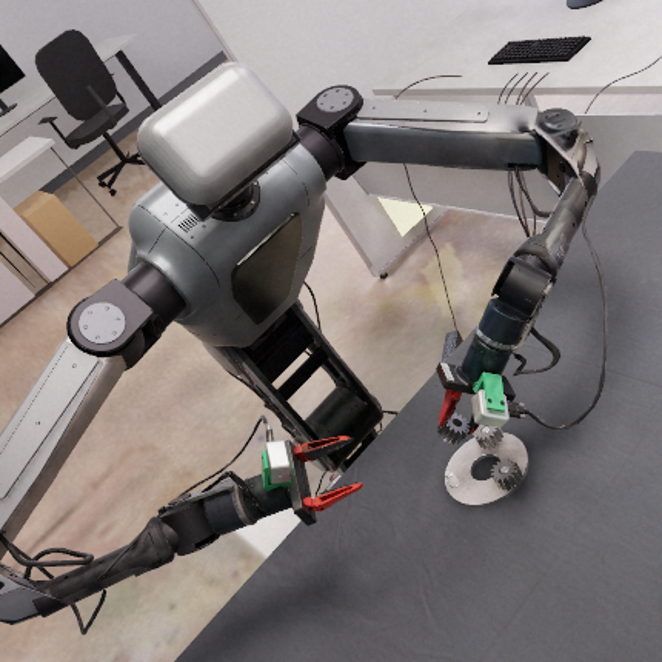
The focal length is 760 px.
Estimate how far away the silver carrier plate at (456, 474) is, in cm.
115.8
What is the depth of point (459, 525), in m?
1.132
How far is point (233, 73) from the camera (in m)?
0.942
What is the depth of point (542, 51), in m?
2.507
